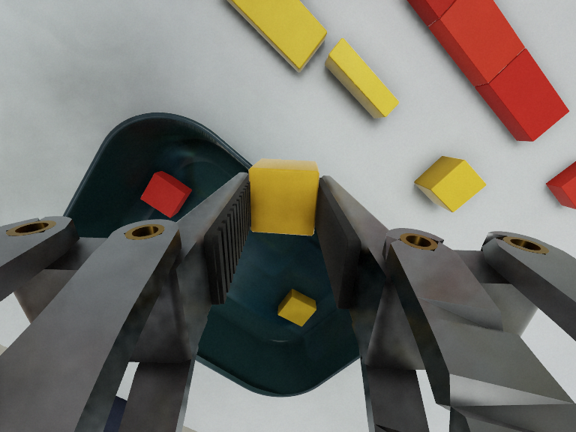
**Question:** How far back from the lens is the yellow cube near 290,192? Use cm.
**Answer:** 9.5

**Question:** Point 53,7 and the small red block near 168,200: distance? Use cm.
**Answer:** 14.8

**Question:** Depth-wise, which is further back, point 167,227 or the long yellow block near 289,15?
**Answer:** long yellow block near 289,15

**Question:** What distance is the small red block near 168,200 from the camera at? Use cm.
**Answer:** 18.7

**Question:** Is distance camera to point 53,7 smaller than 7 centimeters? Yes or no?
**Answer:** No.

